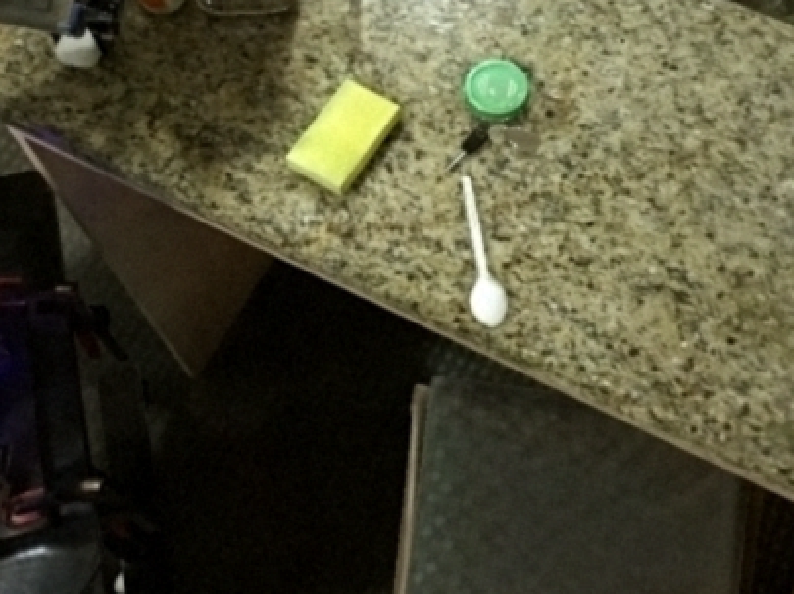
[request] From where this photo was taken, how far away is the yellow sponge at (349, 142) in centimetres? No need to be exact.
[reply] 115
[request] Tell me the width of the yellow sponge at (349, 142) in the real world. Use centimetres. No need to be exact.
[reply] 7
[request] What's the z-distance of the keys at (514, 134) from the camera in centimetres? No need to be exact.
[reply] 118
